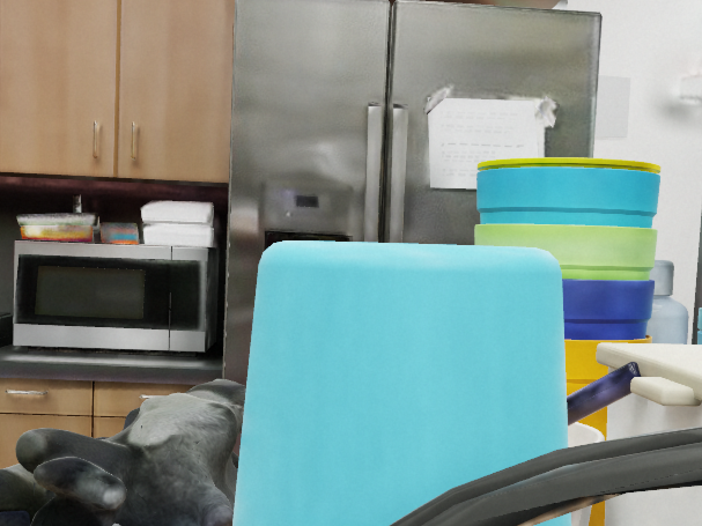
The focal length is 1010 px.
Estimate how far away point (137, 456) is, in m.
0.50
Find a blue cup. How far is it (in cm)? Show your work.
Position in the image: (621, 201)
Opposite edges: (476, 194), (658, 199)
Apparent span = sqrt((658 - 476)^2 + (199 - 194)^2) = 182 px
Actual span ≈ 8.4 cm
Distance from the camera = focal length * actual span / apparent span = 1010 * 8.4 / 182 = 46.6 cm
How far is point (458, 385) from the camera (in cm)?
15.8
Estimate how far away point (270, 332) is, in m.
0.17
